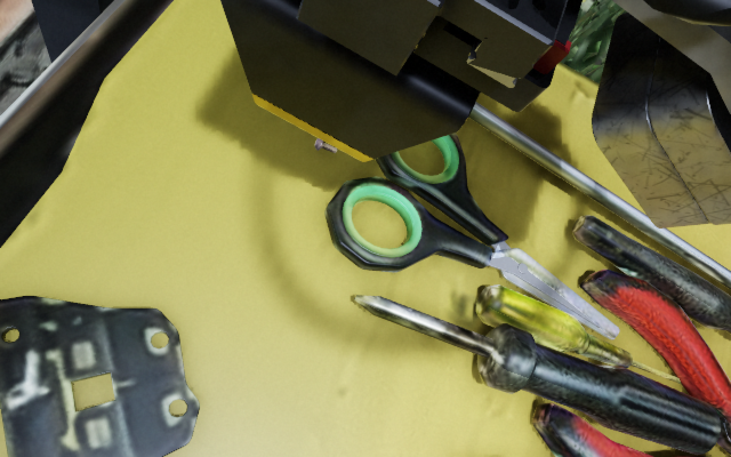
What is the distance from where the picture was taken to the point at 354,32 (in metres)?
0.089

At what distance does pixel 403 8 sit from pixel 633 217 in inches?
7.48

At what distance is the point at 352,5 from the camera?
0.084m

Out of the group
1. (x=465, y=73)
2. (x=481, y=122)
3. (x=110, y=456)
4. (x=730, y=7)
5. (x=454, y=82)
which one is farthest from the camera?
(x=481, y=122)

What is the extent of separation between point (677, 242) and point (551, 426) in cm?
10.4

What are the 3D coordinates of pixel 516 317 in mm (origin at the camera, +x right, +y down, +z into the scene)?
(54, 31, 200)

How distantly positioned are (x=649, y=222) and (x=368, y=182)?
4.82 inches

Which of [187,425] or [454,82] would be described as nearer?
[454,82]

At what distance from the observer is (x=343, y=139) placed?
147 millimetres

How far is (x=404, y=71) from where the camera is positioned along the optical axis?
120 millimetres

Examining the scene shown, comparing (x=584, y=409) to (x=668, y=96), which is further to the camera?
(x=584, y=409)

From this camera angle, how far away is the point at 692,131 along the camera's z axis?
10.8 centimetres

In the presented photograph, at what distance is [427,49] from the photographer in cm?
10.0

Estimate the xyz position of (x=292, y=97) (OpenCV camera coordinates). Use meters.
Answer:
(-0.018, -0.032, 0.139)

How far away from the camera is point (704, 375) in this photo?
218mm

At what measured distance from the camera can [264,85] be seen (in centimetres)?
13.9

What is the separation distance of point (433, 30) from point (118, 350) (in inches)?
5.17
